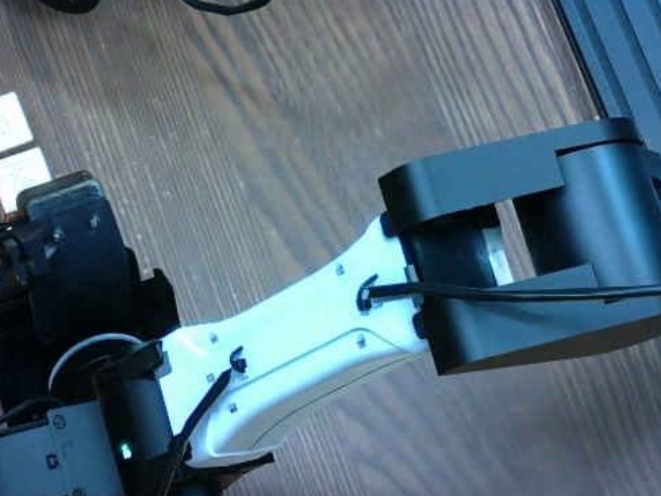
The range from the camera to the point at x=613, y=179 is 1.31 metres.
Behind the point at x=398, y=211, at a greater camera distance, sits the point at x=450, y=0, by 0.44 metres.
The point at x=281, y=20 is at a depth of 1.73 metres.
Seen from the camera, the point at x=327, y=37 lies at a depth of 1.73 metres.
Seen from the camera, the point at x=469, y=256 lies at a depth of 1.32 metres.
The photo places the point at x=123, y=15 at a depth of 1.72 metres.
